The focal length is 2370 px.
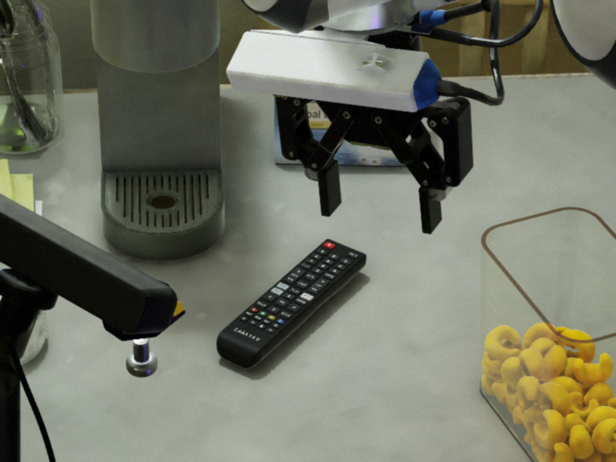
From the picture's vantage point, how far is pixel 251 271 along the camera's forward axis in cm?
205.1

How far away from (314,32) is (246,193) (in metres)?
0.55

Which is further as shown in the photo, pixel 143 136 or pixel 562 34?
pixel 143 136

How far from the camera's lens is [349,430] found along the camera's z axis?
1885mm

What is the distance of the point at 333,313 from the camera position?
6.579 feet

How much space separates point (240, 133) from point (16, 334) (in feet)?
2.60

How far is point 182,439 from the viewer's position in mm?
1875

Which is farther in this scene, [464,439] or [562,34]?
[464,439]

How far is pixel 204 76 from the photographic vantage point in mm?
2064

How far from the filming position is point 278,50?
159.1 cm

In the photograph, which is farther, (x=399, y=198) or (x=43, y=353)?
(x=399, y=198)

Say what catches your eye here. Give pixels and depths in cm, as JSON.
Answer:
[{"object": "black remote control", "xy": [263, 336], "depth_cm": 194.4}, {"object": "grey coffee maker", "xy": [144, 98], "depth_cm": 207.4}]

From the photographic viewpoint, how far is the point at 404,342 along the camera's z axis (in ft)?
6.48

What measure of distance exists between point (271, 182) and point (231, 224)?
0.07 metres

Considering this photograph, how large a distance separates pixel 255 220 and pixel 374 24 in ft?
1.75

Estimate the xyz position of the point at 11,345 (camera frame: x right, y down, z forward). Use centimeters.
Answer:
(-18.0, 6.9, 144.3)

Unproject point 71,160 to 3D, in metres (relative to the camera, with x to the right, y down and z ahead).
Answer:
(-0.217, -0.065, 2.183)

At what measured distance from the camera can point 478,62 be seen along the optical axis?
92.87 inches
